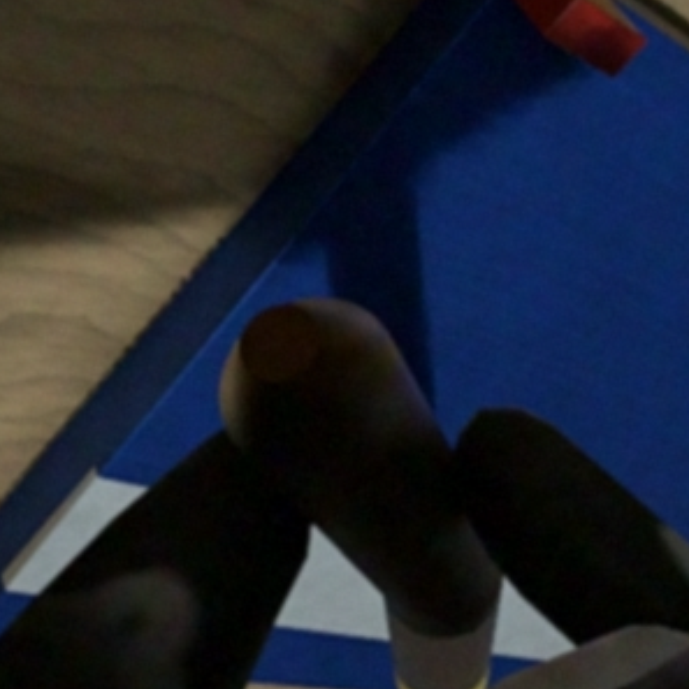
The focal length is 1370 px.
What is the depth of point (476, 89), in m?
0.162
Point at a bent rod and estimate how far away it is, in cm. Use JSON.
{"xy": [332, 360], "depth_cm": 8.2}
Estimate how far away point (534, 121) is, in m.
0.170
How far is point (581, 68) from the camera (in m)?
0.168
